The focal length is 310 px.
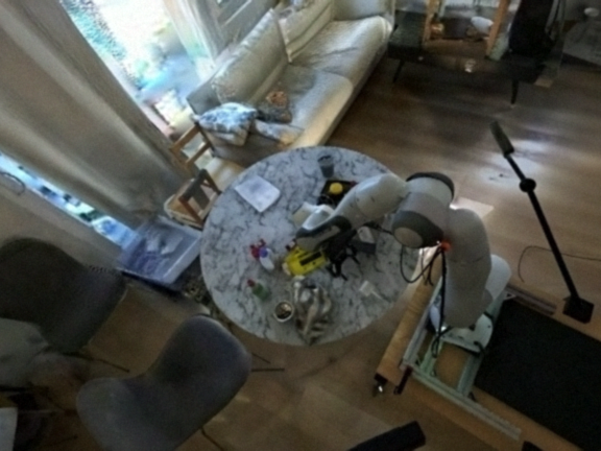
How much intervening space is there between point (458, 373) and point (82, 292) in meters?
2.00

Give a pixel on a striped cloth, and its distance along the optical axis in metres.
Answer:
(310, 302), 1.191 metres

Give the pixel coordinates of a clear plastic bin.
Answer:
[169, 238]

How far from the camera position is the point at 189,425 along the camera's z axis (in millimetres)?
1405

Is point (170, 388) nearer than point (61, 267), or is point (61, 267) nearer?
point (170, 388)

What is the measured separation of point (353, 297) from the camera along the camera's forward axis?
1260 millimetres

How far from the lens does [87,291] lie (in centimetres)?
187.8

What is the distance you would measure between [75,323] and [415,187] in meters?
1.92

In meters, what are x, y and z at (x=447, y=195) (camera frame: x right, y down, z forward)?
(0.358, -0.072, 0.716)

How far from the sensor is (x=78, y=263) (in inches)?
76.53

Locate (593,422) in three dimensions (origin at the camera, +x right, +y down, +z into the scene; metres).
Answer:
(0.955, 0.641, 0.920)

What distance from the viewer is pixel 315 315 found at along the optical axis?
117.6cm

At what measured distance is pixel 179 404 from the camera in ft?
4.84

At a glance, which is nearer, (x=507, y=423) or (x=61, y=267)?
(x=507, y=423)

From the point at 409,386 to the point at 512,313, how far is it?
491mm

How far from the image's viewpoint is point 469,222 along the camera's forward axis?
0.67 meters

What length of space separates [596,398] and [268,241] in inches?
53.05

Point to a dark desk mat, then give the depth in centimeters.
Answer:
[572, 389], 97.1 centimeters

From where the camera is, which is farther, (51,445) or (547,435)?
(51,445)

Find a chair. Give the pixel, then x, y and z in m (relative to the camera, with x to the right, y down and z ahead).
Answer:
(65, 285), at (-1.350, 0.347, 1.908)

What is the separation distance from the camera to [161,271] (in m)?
2.37
